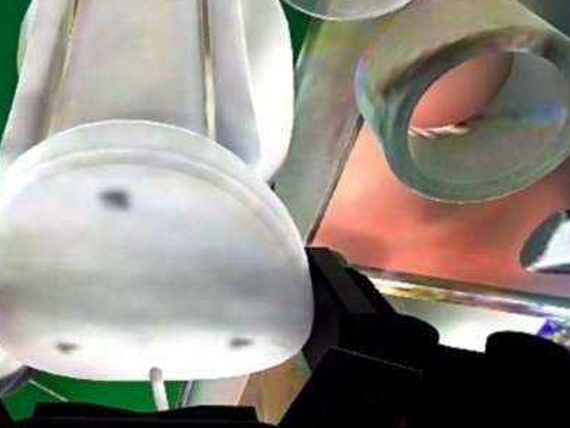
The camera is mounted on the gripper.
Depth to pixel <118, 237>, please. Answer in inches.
~4.3 inches
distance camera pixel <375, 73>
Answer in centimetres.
~35.2 centimetres
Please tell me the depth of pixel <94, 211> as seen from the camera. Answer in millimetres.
~104 millimetres
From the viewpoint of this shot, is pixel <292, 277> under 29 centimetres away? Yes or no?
yes
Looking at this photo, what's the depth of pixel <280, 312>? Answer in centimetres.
~13.4 centimetres
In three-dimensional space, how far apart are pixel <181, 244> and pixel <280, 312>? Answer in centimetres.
~3.1 centimetres
